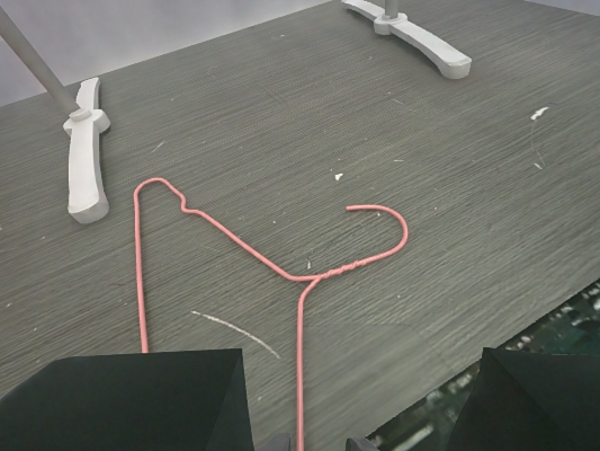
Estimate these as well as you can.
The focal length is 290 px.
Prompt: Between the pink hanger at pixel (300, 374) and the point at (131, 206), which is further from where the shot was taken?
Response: the point at (131, 206)

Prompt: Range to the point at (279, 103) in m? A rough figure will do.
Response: around 0.40 m

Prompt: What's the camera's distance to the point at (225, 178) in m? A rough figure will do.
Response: around 0.31 m

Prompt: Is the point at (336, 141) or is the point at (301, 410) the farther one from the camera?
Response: the point at (336, 141)

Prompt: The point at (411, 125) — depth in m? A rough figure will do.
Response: around 0.33 m

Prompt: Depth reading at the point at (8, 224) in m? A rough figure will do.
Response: around 0.32 m

